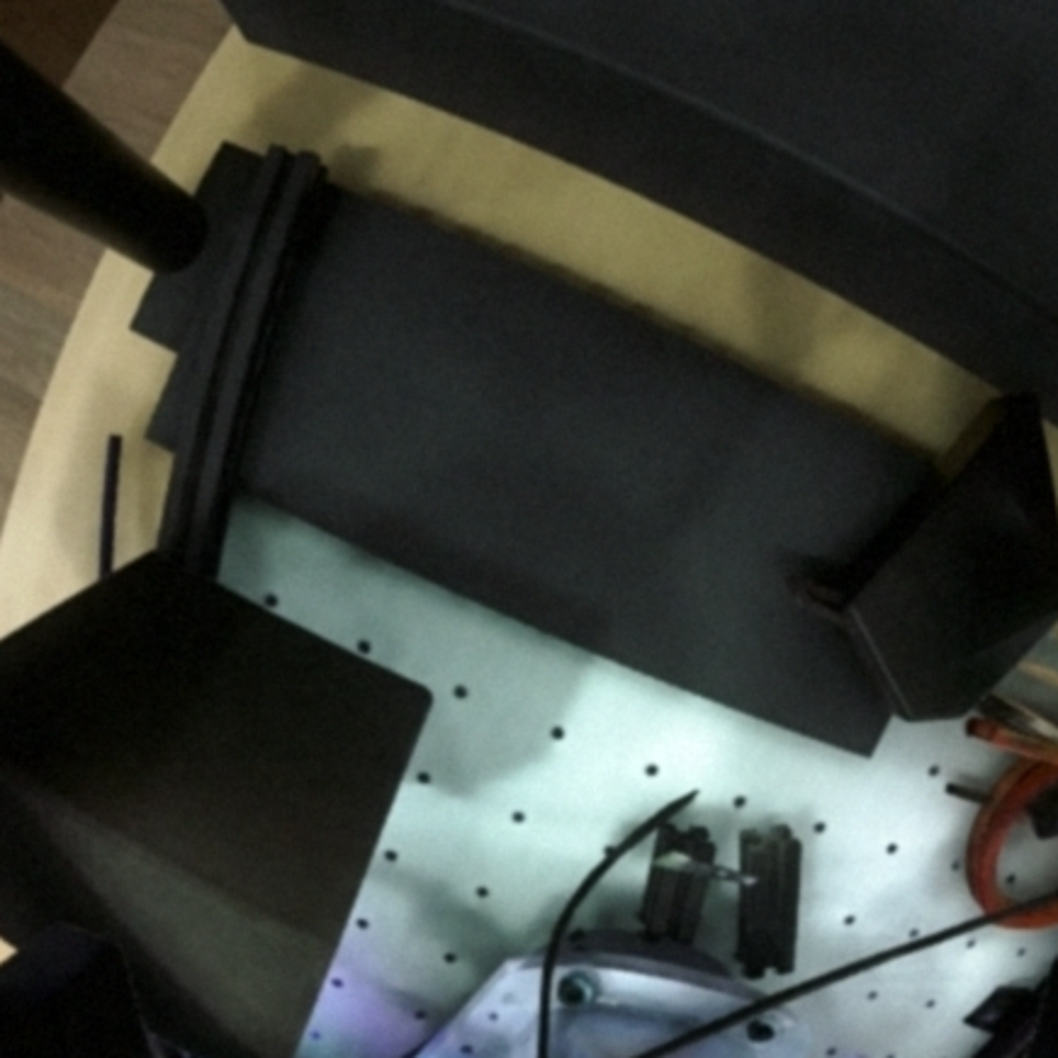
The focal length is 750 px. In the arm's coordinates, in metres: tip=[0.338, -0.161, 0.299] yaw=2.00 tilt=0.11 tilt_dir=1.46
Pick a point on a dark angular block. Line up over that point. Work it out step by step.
Dark angular block: pixel (947, 577)
Going straight down, the gripper lands at: (551, 619)
Gap right in the picture ~ 0.144 m
Gap up in the picture ~ 0.014 m
Picture right, in the arm's axes = (cos(yaw), sin(yaw)) = (cos(2.00), sin(2.00)) = (-0.416, 0.909)
Picture up, in the arm's axes = (-sin(yaw), cos(yaw)) = (-0.909, -0.416)
Move = gap right * picture right + gap up * picture up = 0.144 * (-0.416, 0.909) + 0.014 * (-0.909, -0.416) = (-0.073, 0.125) m
Target = tip + move = (0.338, -0.161) + (-0.073, 0.125) = (0.265, -0.036) m
Length of the move = sqrt((-0.073)**2 + 0.125**2) = 0.145 m
Lined up before the move (within 0.02 m)? 0.145 >= 0.02, so no
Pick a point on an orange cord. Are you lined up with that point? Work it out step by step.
Orange cord: pixel (988, 896)
Going straight down, the gripper lands at: (551, 619)
Gap right in the picture ~ 0.195 m
Gap up in the picture ~ -0.142 m
Picture right, in the arm's axes = (cos(yaw), sin(yaw)) = (cos(2.00), sin(2.00)) = (-0.416, 0.909)
Picture up, in the arm's axes = (-sin(yaw), cos(yaw)) = (-0.909, -0.416)
Move = gap right * picture right + gap up * picture up = 0.195 * (-0.416, 0.909) + (-0.142) * (-0.909, -0.416) = (0.048, 0.236) m
Target = tip + move = (0.338, -0.161) + (0.048, 0.236) = (0.386, 0.075) m
Length of the move = sqrt(0.048**2 + 0.236**2) = 0.241 m
Lined up (within 0.02 m)? 0.241 >= 0.02, so no
